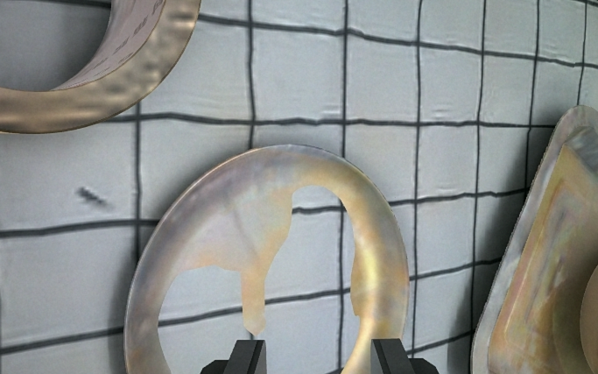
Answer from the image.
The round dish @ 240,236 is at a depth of 0.250 m.
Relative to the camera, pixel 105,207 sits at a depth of 0.218 m.
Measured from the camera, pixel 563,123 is 0.347 m away.
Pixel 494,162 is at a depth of 0.343 m.
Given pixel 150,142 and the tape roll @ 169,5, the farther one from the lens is pixel 150,142.
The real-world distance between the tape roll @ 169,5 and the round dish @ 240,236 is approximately 0.105 m.
